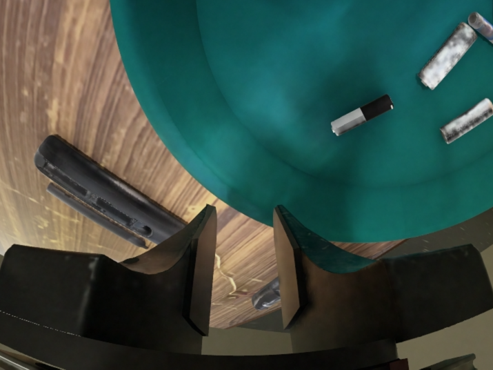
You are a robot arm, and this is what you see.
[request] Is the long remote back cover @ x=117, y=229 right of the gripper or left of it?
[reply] left
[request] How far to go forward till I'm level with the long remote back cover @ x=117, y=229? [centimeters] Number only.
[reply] 6.3
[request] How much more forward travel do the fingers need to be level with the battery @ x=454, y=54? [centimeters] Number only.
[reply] 4.8
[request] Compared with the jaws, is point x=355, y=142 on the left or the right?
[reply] right
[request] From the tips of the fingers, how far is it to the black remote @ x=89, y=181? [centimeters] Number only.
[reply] 15.6
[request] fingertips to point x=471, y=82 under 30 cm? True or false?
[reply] true
